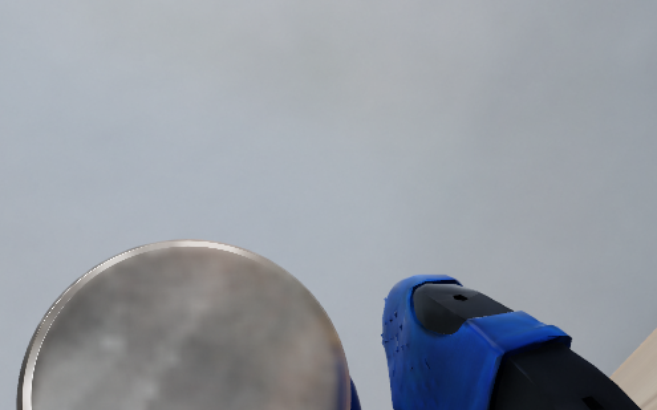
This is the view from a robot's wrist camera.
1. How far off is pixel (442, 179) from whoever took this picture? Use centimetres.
approximately 89.6 cm
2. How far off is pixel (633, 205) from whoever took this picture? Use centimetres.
approximately 88.0 cm
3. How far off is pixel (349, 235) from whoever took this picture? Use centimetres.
approximately 89.6 cm
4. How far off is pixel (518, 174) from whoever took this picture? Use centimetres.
approximately 89.1 cm
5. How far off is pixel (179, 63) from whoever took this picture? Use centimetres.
approximately 93.0 cm
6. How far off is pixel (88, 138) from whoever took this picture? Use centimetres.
approximately 92.8 cm
